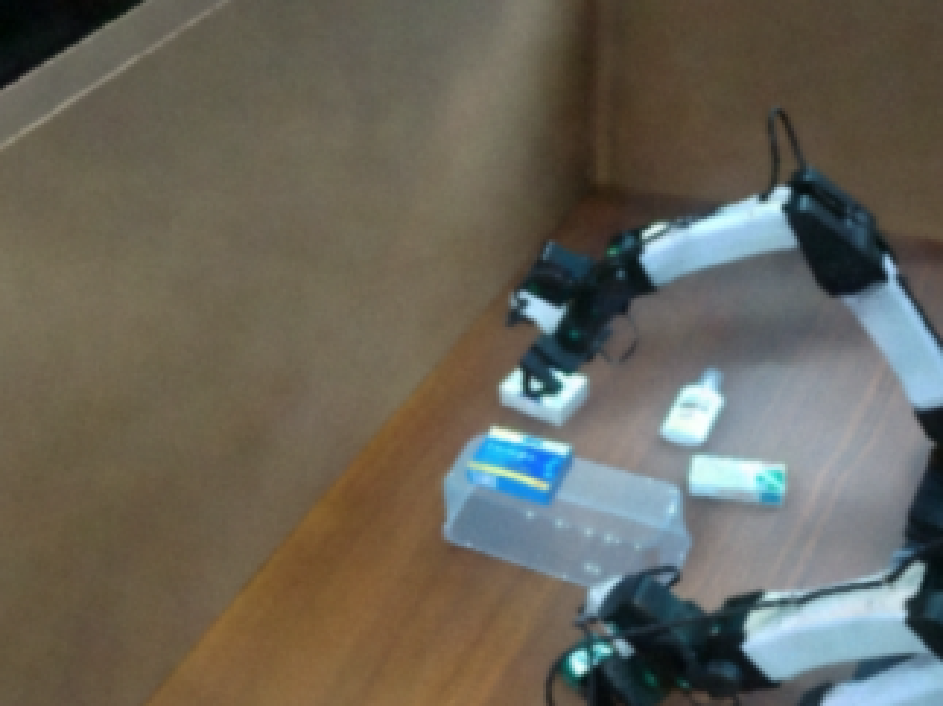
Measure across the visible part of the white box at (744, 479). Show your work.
Real size ≈ 12.2 cm
Edges: (689, 473), (784, 485)
Size in the image = √((784 − 689)² + (485 − 473)²) = 96 px
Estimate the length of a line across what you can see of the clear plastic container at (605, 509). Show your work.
Real size ≈ 31.9 cm
Edges: (444, 482), (685, 551)
Size in the image = √((685 − 444)² + (551 − 482)²) = 251 px
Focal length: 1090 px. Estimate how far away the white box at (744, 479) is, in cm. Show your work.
Distance from the camera = focal length × real size ÷ size in the image = 1090 × 12.2 ÷ 96 = 138.5 cm
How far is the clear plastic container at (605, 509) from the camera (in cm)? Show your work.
Distance from the camera = focal length × real size ÷ size in the image = 1090 × 31.9 ÷ 251 = 138.5 cm
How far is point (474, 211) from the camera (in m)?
1.727
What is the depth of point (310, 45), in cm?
127.2
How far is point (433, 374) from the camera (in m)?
1.755
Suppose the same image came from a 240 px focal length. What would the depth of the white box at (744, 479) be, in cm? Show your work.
Distance from the camera = focal length × real size ÷ size in the image = 240 × 12.2 ÷ 96 = 30.5 cm
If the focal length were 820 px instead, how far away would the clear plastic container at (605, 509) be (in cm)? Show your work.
Distance from the camera = focal length × real size ÷ size in the image = 820 × 31.9 ÷ 251 = 104.2 cm
